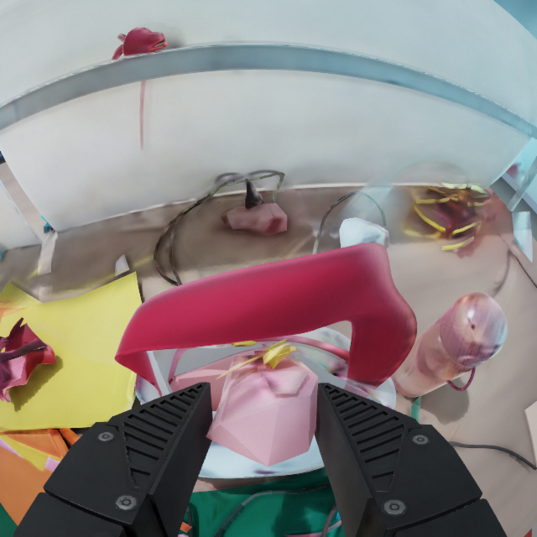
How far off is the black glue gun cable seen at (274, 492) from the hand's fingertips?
207 millimetres
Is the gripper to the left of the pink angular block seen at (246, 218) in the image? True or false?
false
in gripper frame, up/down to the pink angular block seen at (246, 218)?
151 millimetres up
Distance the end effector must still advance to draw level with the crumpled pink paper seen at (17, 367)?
111 millimetres
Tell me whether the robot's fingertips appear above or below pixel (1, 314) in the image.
below
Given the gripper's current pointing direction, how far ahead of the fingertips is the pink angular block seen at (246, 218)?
345 millimetres
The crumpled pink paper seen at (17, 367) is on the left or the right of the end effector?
left
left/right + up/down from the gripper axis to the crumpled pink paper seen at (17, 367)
315 millimetres left / 62 millimetres down
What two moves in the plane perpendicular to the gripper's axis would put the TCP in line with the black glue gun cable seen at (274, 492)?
9 millimetres right / 174 millimetres down
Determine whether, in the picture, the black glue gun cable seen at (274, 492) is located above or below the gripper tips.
below
